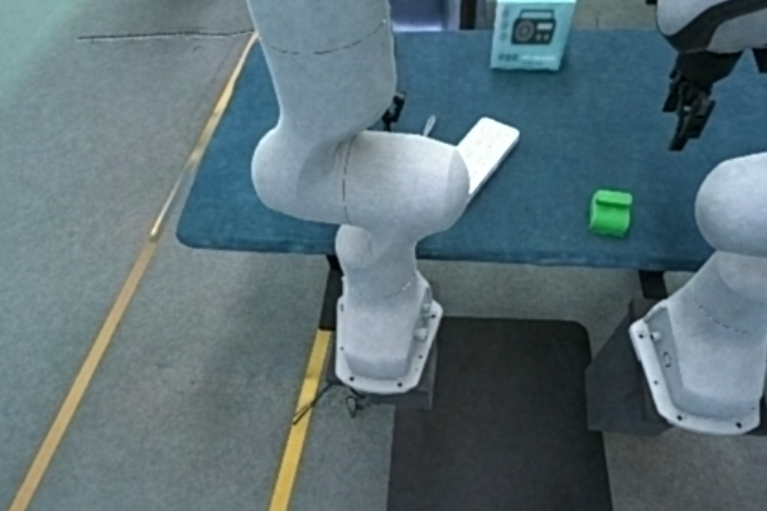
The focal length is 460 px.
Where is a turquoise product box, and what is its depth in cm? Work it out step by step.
Location: (538, 14)
Edges: (496, 18), (569, 26)
Span in the image = √((569 − 496)² + (26 − 18)²) = 73 px
Actual span ≈ 16.6 cm
Distance from the camera = focal length × actual span / span in the image = 460 × 16.6 / 73 = 104.6 cm
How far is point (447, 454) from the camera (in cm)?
123.7
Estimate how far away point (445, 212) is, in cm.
49.1
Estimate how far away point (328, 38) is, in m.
0.34
